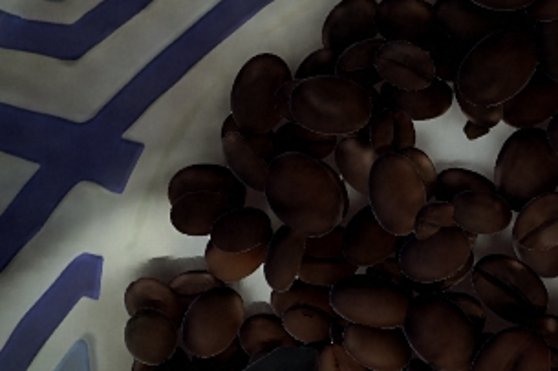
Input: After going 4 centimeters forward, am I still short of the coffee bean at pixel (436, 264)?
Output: no
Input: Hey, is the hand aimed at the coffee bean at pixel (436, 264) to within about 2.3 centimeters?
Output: yes
